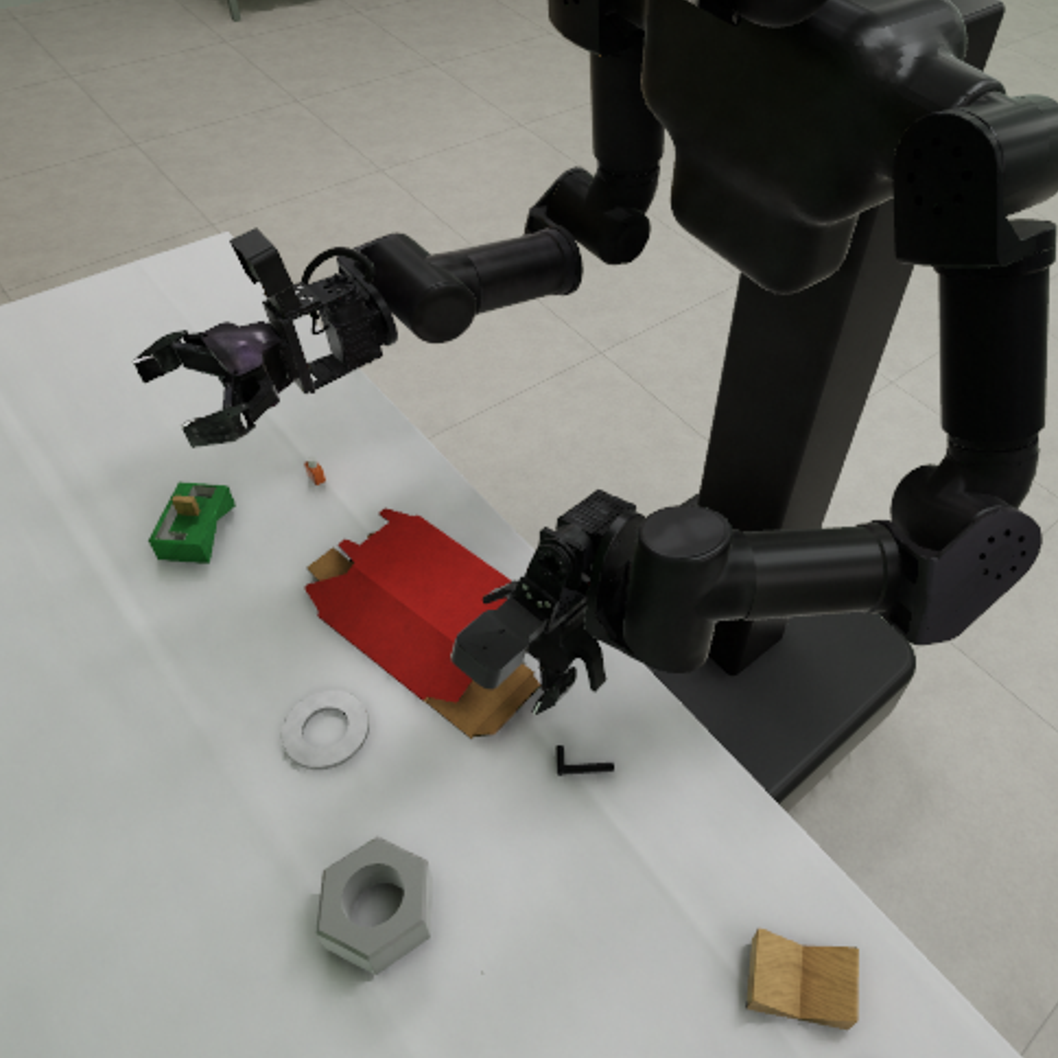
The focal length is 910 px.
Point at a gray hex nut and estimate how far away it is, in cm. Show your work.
Position in the image: (416, 884)
Endpoints: (321, 877), (430, 932)
Apparent size = √((430 - 321)² + (932 - 877)²) = 122 px
Physical size ≈ 10.2 cm
Depth = focal length × physical size / apparent size = 910 × 10.2 / 122 = 76.1 cm
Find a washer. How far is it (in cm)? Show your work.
Position in the image: (337, 698)
Endpoints: (281, 730), (368, 730)
Apparent size = 368 - 281 = 87 px
Physical size ≈ 8.3 cm
Depth = focal length × physical size / apparent size = 910 × 8.3 / 87 = 86.8 cm
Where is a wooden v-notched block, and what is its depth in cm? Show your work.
Position in the image: (790, 971)
Endpoints: (749, 968), (858, 990)
Apparent size = √((858 - 749)² + (990 - 968)²) = 111 px
Physical size ≈ 9.2 cm
Depth = focal length × physical size / apparent size = 910 × 9.2 / 111 = 75.4 cm
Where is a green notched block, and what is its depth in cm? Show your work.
Position in the image: (178, 521)
Endpoints: (174, 561), (209, 485)
Apparent size = √((209 - 174)² + (561 - 485)²) = 84 px
Physical size ≈ 9.5 cm
Depth = focal length × physical size / apparent size = 910 × 9.5 / 84 = 102.9 cm
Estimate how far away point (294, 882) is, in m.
0.81
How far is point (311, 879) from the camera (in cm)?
80.7
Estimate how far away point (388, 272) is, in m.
0.98
